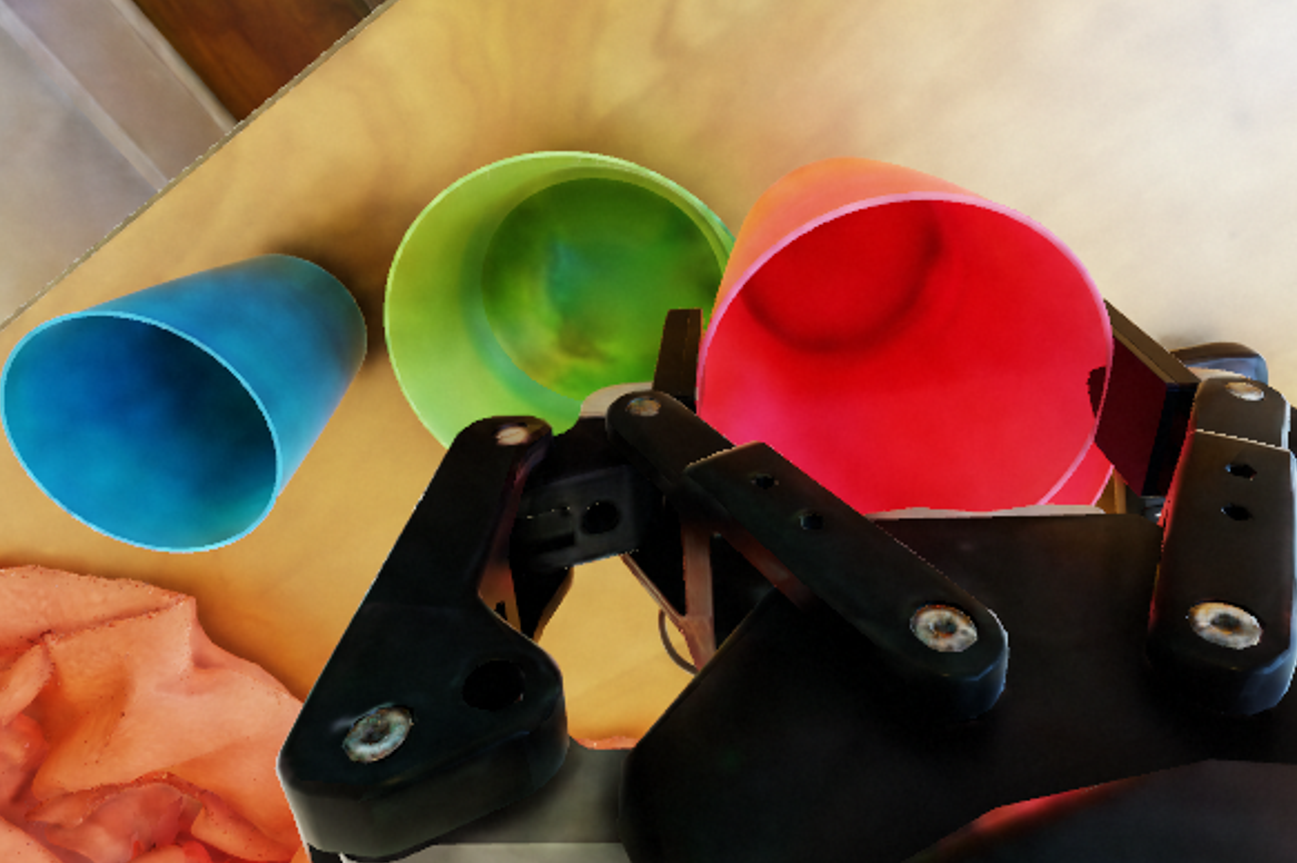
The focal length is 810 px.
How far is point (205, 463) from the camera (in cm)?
26.8
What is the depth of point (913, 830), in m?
0.06
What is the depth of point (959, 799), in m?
0.06
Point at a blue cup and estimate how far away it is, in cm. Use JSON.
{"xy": [154, 432], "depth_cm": 26.4}
